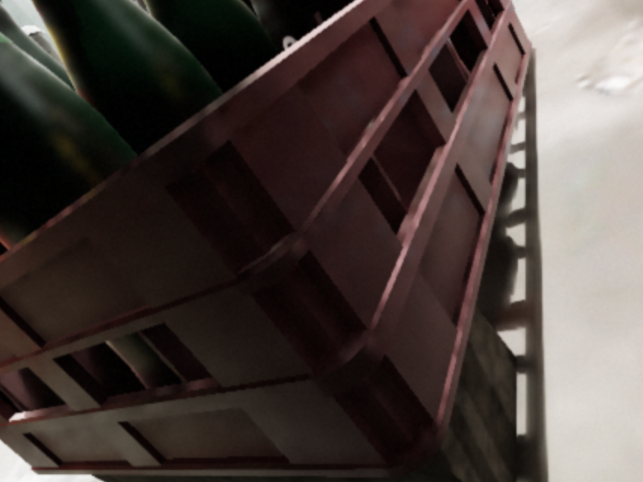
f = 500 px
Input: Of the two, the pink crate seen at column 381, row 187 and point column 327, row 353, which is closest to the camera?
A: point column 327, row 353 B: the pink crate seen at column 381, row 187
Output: A
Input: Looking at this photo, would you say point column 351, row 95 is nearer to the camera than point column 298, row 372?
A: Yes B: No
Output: B
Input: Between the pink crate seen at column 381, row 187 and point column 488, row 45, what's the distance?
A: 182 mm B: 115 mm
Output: A
